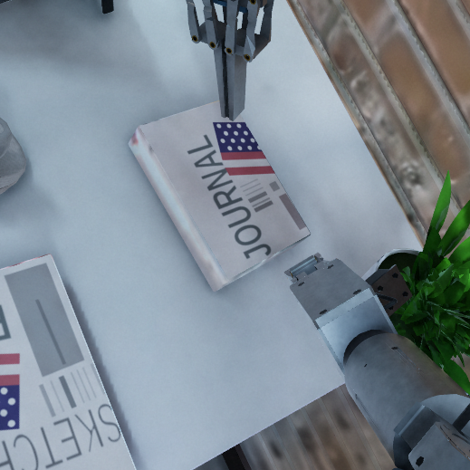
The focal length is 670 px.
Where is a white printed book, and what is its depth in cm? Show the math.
Position in the image: (221, 197)
Edge pixels: (176, 114), (263, 264)
Span in the image = sqrt((263 - 176)^2 + (264 - 114)^2) = 173 px
Actual span: about 17.1 cm
Distance from the camera = focal length * actual span / span in the image = 670 * 17.1 / 173 = 66.2 cm
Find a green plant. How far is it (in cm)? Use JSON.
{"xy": [436, 321], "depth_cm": 57.2}
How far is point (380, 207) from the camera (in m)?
0.782
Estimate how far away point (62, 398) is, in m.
0.513
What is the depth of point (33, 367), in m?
0.512
